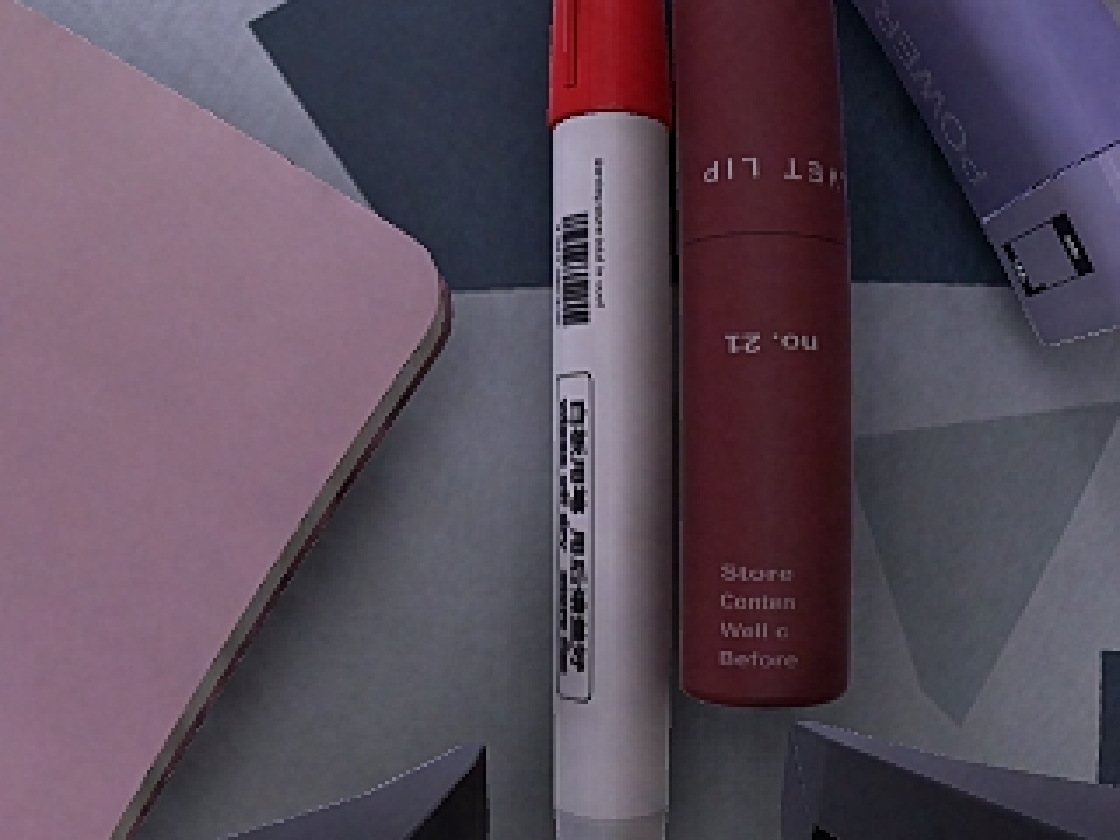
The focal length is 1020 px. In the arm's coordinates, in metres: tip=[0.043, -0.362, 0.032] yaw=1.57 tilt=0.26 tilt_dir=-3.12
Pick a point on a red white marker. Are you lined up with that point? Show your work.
Red white marker: at (614, 712)
Going straight down, the gripper lands at: (630, 765)
Offset right in the picture ≈ -0.002 m
Offset up in the picture ≈ 0.007 m
Picture right, in the arm's axes = (cos(yaw), sin(yaw)) = (cos(1.57), sin(1.57)) = (0.001, 1.000)
Picture up, in the arm's axes = (-sin(yaw), cos(yaw)) = (-1.000, 0.001)
Move = offset right × picture right + offset up × picture up = -0.002 × (0.001, 1.000) + 0.007 × (-1.000, 0.001) = (-0.007, -0.002) m
New position = tip + move = (0.043, -0.362) + (-0.007, -0.002) = (0.036, -0.364) m
Length of the move = √((-0.007)² + (-0.002)²) = 0.007 m
Lined up (within 0.02 m)? 0.007 < 0.02, so yes
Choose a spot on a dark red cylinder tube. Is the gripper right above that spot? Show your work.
Dark red cylinder tube: at (761, 621)
Going straight down, the gripper lands at: (630, 765)
Offset right in the picture ≈ 0.015 m
Offset up in the picture ≈ 0.019 m
Picture right, in the arm's axes = (cos(yaw), sin(yaw)) = (cos(1.57), sin(1.57)) = (0.001, 1.000)
Picture up, in the arm's axes = (-sin(yaw), cos(yaw)) = (-1.000, 0.001)
Move = offset right × picture right + offset up × picture up = 0.015 × (0.001, 1.000) + 0.019 × (-1.000, 0.001) = (-0.019, 0.015) m
New position = tip + move = (0.043, -0.362) + (-0.019, 0.015) = (0.024, -0.347) m
Length of the move = √((-0.019)² + 0.015²) = 0.024 m
Lined up (within 0.02 m)? 0.024 ≥ 0.02, so no
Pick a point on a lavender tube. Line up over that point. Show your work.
Lavender tube: at (1002, 5)
Going straight down, the gripper lands at: (630, 765)
Offset right in the picture ≈ 0.043 m
Offset up in the picture ≈ 0.094 m
Picture right, in the arm's axes = (cos(yaw), sin(yaw)) = (cos(1.57), sin(1.57)) = (0.001, 1.000)
Picture up, in the arm's axes = (-sin(yaw), cos(yaw)) = (-1.000, 0.001)
Move = offset right × picture right + offset up × picture up = 0.043 × (0.001, 1.000) + 0.094 × (-1.000, 0.001) = (-0.094, 0.043) m
New position = tip + move = (0.043, -0.362) + (-0.094, 0.043) = (-0.051, -0.319) m
Length of the move = √((-0.094)² + 0.043²) = 0.103 m
Lined up before the move (within 0.02 m)? 0.103 ≥ 0.02, so no
